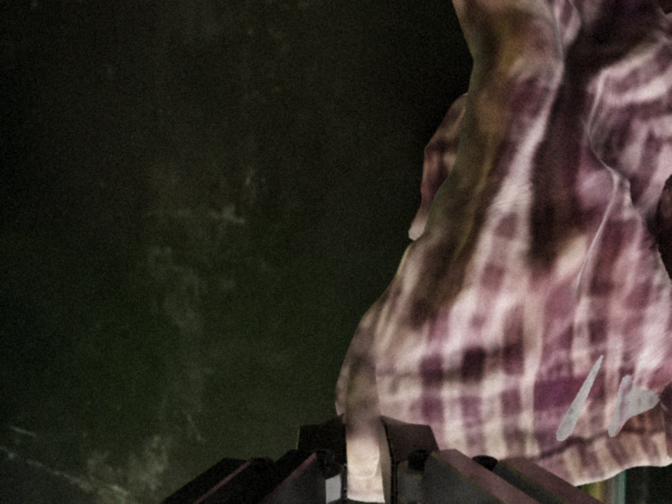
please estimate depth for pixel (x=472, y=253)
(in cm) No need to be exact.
21 centimetres
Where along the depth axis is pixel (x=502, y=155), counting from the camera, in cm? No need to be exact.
21 centimetres
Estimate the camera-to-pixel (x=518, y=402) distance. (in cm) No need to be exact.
23 centimetres
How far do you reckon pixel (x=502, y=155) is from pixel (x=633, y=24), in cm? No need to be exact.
7 centimetres
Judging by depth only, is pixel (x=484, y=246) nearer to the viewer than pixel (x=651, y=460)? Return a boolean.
true
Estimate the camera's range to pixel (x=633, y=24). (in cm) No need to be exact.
23 centimetres
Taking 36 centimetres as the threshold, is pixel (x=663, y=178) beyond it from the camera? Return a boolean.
false
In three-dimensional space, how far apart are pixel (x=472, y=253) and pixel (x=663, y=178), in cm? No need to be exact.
7 centimetres
